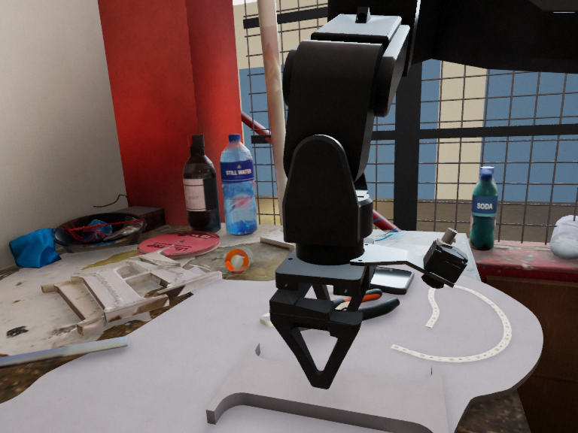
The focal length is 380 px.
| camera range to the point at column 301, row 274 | 28.2 centimeters |
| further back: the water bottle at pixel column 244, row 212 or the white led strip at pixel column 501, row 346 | the water bottle |
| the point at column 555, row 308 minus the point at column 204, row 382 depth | 40.9 centimeters |
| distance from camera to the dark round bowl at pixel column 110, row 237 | 87.4 centimeters |
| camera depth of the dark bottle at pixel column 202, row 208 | 93.5 centimeters |
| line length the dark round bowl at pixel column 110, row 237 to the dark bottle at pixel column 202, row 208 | 21.8 centimeters |
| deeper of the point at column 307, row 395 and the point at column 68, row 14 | the point at column 68, row 14 |
